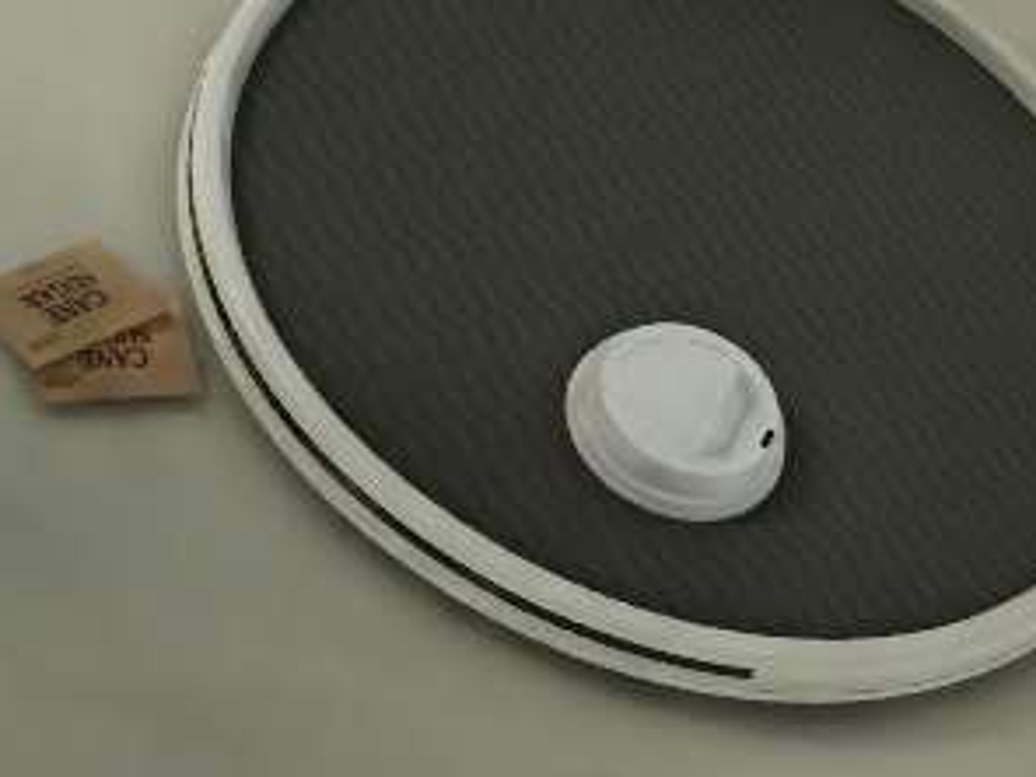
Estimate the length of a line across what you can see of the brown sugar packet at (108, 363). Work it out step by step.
True size ~ 5.9 cm
Edges: (35, 381), (188, 345)
Size in the image = sqrt((188 - 35)**2 + (381 - 345)**2) = 157 px
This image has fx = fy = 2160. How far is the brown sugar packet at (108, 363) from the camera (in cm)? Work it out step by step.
Distance = focal length * true size / size in the image = 2160 * 5.9 / 157 = 81.2 cm
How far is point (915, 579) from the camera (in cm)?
86.4
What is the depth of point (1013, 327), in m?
0.978
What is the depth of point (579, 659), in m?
0.816
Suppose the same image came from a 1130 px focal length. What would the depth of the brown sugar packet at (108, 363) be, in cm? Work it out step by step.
Distance = focal length * true size / size in the image = 1130 * 5.9 / 157 = 42.5 cm
